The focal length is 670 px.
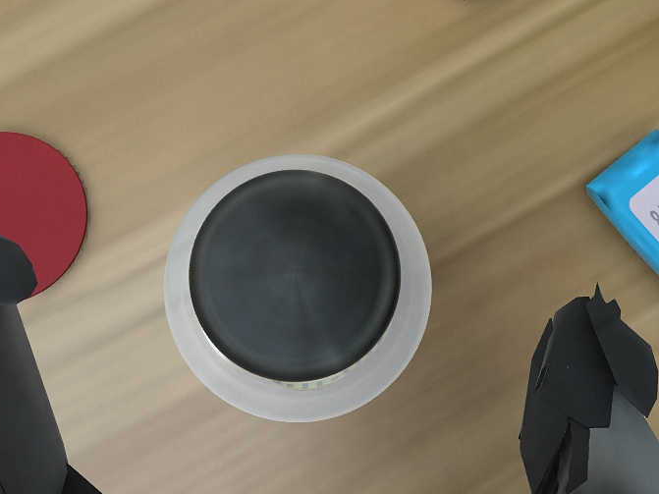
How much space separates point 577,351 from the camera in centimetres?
11.0

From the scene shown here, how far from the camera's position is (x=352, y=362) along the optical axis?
12.6 cm

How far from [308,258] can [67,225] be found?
0.859 feet

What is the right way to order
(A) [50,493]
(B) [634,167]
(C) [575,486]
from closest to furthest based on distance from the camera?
1. (C) [575,486]
2. (A) [50,493]
3. (B) [634,167]

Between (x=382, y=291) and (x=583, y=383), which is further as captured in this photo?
(x=382, y=291)

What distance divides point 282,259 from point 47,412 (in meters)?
0.05

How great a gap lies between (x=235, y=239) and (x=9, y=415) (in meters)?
0.05

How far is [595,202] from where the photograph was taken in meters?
0.36

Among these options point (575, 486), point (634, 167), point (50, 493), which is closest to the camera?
point (575, 486)

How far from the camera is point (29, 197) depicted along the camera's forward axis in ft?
1.15

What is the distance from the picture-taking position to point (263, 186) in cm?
12.7

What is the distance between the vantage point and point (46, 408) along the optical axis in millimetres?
118

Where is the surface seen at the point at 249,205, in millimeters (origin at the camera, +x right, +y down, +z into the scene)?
(-15, -8, 126)

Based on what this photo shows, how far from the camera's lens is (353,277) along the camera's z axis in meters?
0.12

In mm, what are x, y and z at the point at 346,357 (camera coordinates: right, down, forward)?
(3, 20, 124)

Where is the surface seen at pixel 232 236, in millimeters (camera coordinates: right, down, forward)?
(-18, -2, 125)

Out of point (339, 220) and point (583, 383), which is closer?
point (583, 383)

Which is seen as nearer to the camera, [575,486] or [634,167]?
[575,486]

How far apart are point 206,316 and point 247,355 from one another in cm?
1.0

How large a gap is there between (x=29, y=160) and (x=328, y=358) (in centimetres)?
28.6

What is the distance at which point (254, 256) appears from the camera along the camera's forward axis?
0.410ft

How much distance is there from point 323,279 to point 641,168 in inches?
11.01

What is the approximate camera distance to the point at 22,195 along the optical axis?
1.150ft
